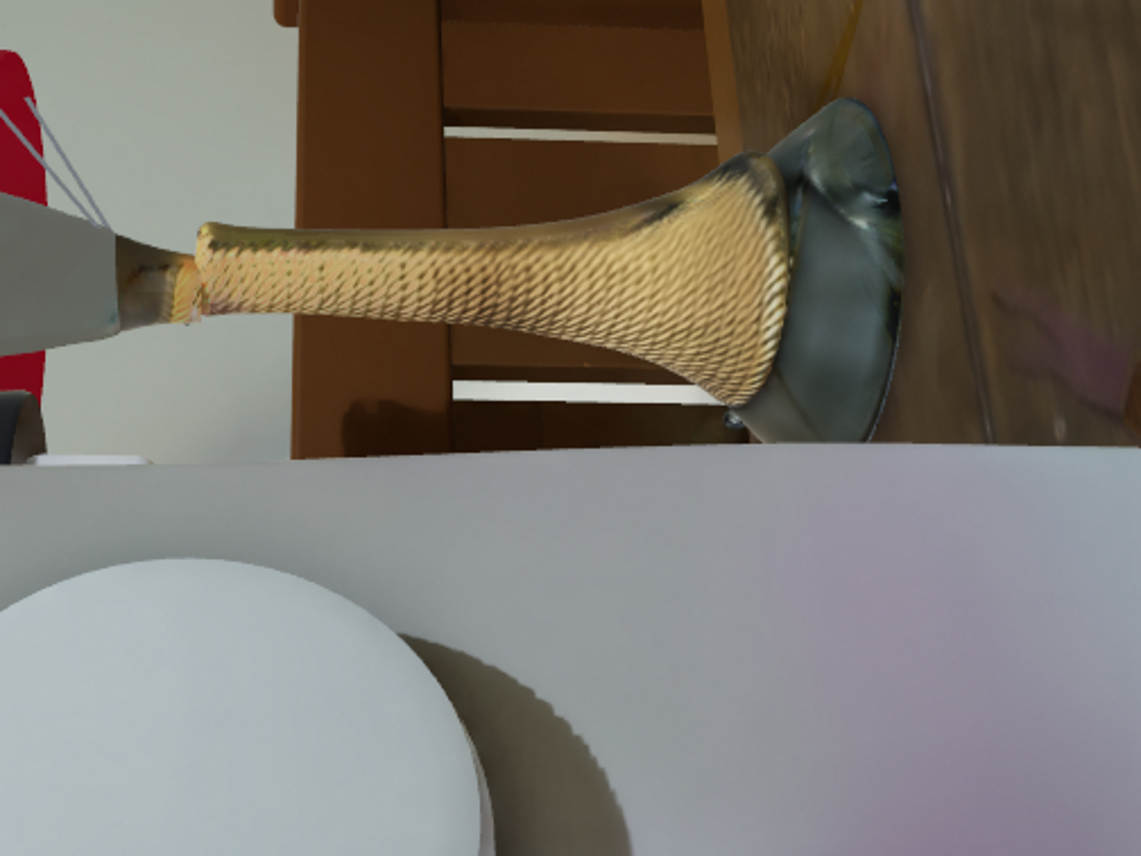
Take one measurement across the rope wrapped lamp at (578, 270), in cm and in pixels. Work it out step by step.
Actual size ≈ 28.8 cm
Edge pixels: (116, 270), (903, 270)
Apparent size = 903 − 116 = 787 px
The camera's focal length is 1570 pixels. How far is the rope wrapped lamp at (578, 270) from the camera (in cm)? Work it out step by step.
Depth = focal length × actual size ÷ apparent size = 1570 × 28.8 ÷ 787 = 57.5 cm
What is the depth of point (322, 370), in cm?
77.4
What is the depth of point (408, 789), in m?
0.159
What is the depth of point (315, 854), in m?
0.153
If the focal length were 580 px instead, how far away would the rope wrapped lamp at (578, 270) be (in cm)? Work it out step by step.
Depth = focal length × actual size ÷ apparent size = 580 × 28.8 ÷ 787 = 21.2 cm
